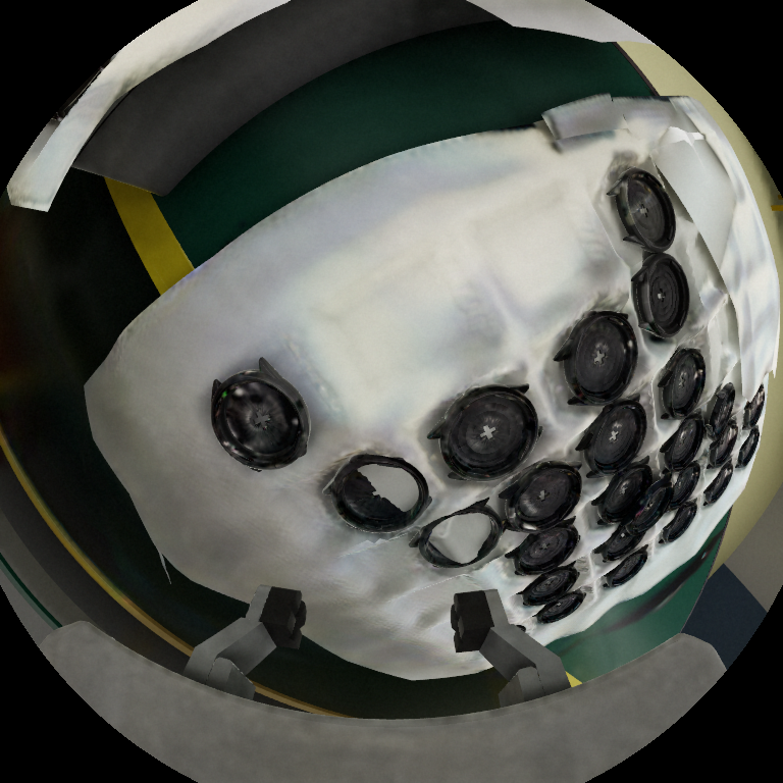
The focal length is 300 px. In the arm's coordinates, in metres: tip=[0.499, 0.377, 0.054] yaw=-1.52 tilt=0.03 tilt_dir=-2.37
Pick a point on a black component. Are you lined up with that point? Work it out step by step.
Black component: at (487, 546)
Spot straight below the gripper: (378, 505)
Error right in the image ≈ 0.060 m
Error up in the image ≈ -0.030 m
Image right, in the arm's axes = (cos(yaw), sin(yaw)) = (cos(-1.52), sin(-1.52)) = (0.051, -0.999)
Image up, in the arm's axes = (-sin(yaw), cos(yaw)) = (0.999, 0.051)
Move = error right * image right + error up * image up = 0.060 * (0.051, -0.999) + (-0.030) * (0.999, 0.051) = (-0.027, -0.061) m
Target = tip + move = (0.499, 0.377) + (-0.027, -0.061) = (0.472, 0.316) m
Distance to move = sqrt((-0.027)^2 + (-0.061)^2) = 0.067 m
Lined up (within 0.02 m)? 0.067 >= 0.02, so no
